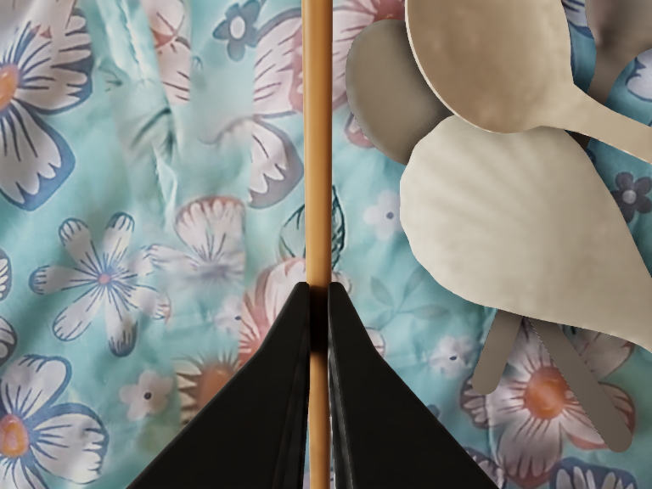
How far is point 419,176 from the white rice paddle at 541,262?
~5.1 centimetres.
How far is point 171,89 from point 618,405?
~21.2 centimetres.
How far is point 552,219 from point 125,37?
~16.3 centimetres.
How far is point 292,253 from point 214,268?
~3.1 centimetres.
